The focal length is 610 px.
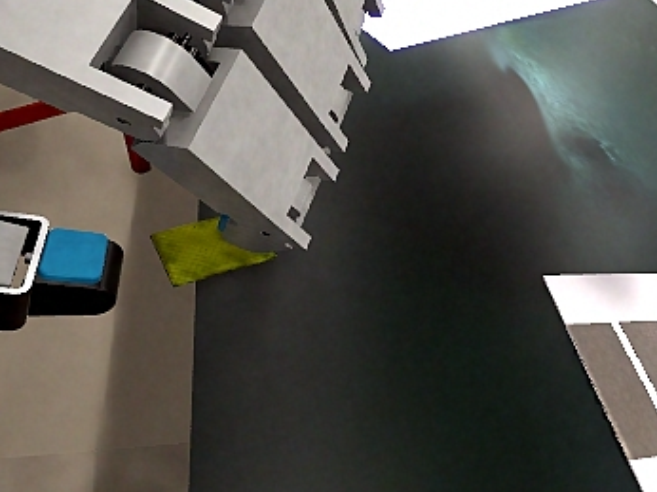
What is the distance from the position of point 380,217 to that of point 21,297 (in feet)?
0.420

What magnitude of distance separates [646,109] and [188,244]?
310 millimetres

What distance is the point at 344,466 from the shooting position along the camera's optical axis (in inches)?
7.30

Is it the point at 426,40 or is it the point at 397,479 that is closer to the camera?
the point at 397,479

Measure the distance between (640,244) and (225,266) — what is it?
0.627 ft

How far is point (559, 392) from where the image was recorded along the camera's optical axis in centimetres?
21.2

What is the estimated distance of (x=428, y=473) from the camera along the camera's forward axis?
0.613ft

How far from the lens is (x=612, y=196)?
29.8cm

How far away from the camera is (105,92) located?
12.1 centimetres

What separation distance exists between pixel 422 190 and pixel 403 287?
0.197 feet

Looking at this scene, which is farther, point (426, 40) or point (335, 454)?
point (426, 40)

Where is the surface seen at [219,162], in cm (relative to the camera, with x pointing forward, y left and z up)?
(14.1, 2.3, 1.9)

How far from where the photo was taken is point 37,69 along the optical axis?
0.121m

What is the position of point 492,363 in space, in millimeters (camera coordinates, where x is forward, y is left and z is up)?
(216, -59, -42)

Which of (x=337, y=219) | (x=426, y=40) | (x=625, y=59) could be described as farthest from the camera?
(x=625, y=59)

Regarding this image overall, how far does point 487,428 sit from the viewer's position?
0.199 metres

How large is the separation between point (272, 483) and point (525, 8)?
408 millimetres

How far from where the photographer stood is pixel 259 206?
15.7 centimetres

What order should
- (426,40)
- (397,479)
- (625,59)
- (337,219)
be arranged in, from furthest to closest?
1. (625,59)
2. (426,40)
3. (337,219)
4. (397,479)

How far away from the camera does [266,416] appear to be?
193mm

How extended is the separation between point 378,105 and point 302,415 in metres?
0.180

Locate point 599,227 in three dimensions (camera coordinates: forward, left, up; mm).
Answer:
(279, -131, 9)
